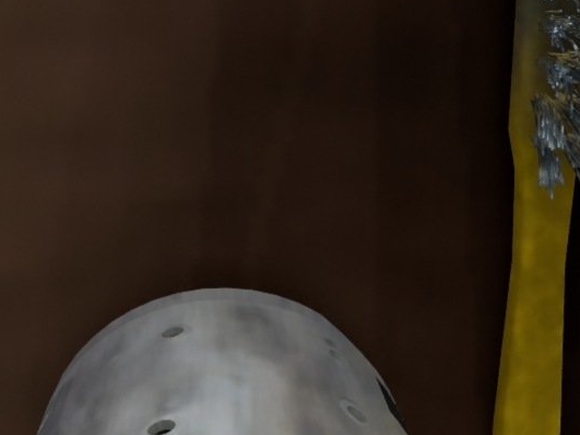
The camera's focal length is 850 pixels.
Let me check the distance from the point at (167,413) to the yellow handled wire brush at pixel (525,395).
about 3.5 inches
Let me check the distance from the point at (18,380) to the point at (391,237).
about 2.8 inches
Let me check the distance from the point at (125,431) to the point at (399,364).
about 3.2 inches
Let me check the distance from the point at (341,218) to the point at (108,302).
about 1.7 inches
What's the camera's distance to the point at (125,431)?
about 3.4 inches
What distance separates the yellow handled wire brush at pixel (525,395) from the camera?
about 6.1 inches
